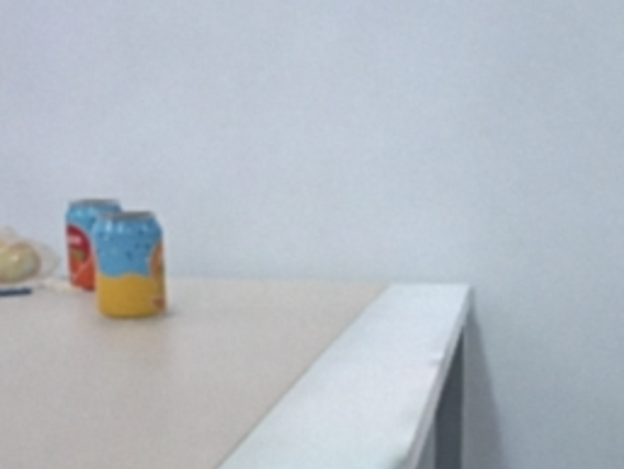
**From the camera, how far is the spot at (44, 360)?
A) 191 mm
B) 770 mm
C) 383 mm**
B)

**From the camera, how far is the spot at (324, 443)?
A) 558 mm
B) 294 mm**
A)

**From the camera, how far is the yellow bread at pixel (10, 268)?
A) 1098 mm
B) 121 mm
C) 252 mm
D) 526 mm**
A)

**From the camera, how far is the spot at (129, 445)?
A) 349 mm
B) 897 mm
C) 560 mm**
C)

**From the camera, how far is the spot at (10, 411)?
A) 300 mm
B) 635 mm**
B)

**From the camera, how far is the spot at (440, 448)?
A) 1033 mm
B) 2013 mm**
A)

**How far is the spot at (59, 319) from me, looking through this camera?
A) 426 mm
B) 931 mm
C) 630 mm**
B)

**What's the camera's distance to the spot at (81, 397)?
A) 465 mm
B) 664 mm
C) 325 mm**
B)

